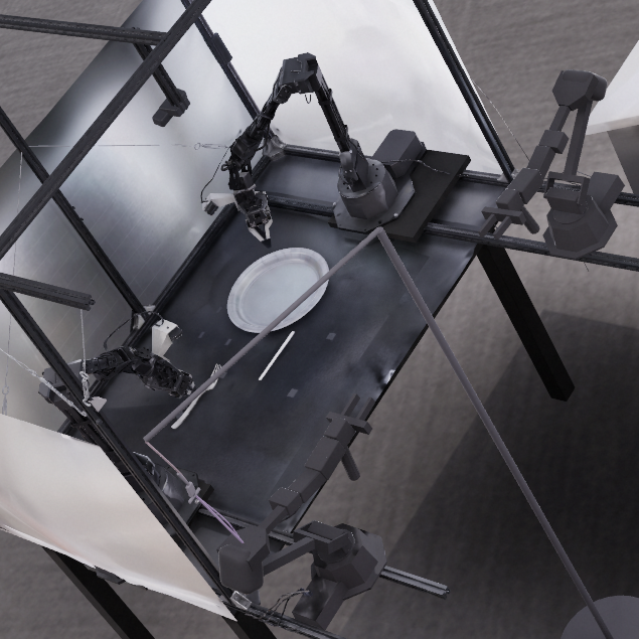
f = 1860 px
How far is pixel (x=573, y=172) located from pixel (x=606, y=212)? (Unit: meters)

approximately 0.14 metres

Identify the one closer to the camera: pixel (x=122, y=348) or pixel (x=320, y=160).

pixel (x=122, y=348)

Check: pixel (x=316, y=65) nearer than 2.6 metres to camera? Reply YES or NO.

NO

